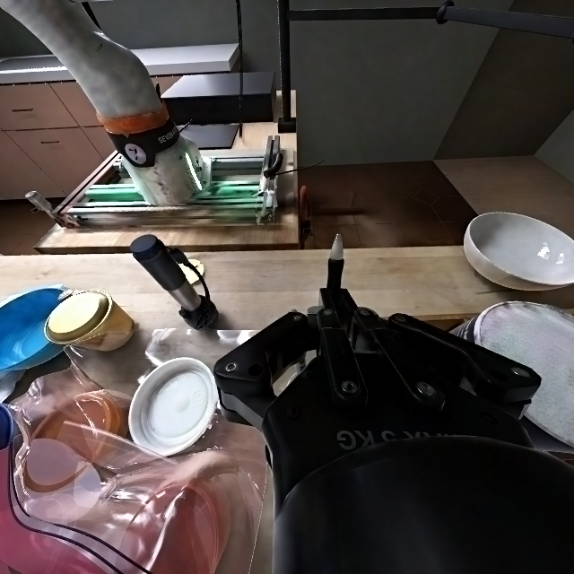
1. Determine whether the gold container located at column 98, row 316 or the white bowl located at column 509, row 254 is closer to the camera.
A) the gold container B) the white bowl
A
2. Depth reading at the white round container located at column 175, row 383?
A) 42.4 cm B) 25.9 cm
B
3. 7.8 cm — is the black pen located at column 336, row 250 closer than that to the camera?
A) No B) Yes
A
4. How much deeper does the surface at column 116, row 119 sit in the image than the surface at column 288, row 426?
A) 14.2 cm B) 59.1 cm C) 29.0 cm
C
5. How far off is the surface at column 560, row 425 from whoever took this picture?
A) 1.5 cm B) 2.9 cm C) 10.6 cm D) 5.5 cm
C
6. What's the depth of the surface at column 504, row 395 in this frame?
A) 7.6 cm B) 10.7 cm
A
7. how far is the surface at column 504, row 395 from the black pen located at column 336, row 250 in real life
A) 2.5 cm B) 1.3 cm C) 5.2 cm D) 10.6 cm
D
